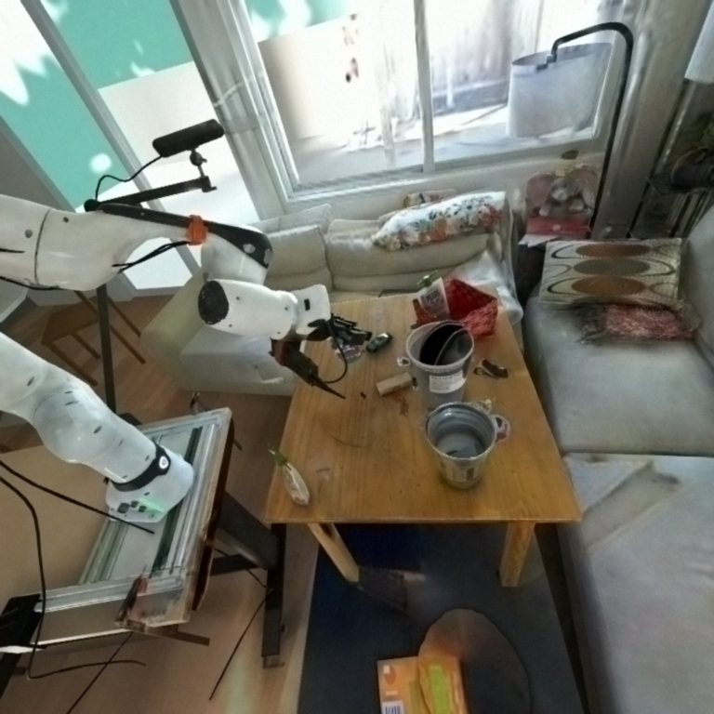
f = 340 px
depth at the patterned cushion near 615,276:
4.5 ft
nearer of the surface at 251,606 and the potted plant near 688,177:
the surface at 251,606
distance the potted plant near 688,177 to the surface at 386,418:
6.2 ft
distance between the surface at 251,606 and the surface at 200,674:
0.8 ft
